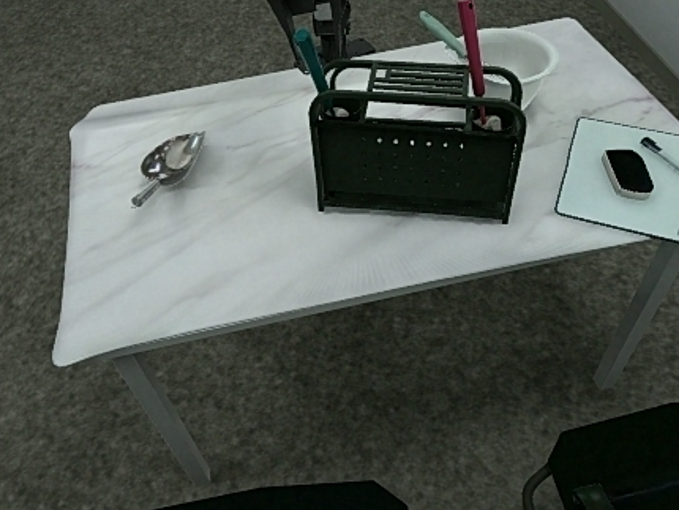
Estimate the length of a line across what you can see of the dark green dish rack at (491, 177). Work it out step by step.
Real size ~ 26.5 cm
Opposite edges: (411, 211), (421, 63)
Size in pixels = sqrt((421 - 411)**2 + (211 - 63)**2) = 148 px
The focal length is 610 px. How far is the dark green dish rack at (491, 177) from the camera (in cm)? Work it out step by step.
Depth = focal length * real size / size in pixels = 610 * 26.5 / 148 = 109.2 cm
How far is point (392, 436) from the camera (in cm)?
159.4
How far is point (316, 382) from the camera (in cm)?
171.3
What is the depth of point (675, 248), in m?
1.198
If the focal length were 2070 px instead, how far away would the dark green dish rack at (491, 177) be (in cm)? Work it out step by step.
Depth = focal length * real size / size in pixels = 2070 * 26.5 / 148 = 370.6 cm
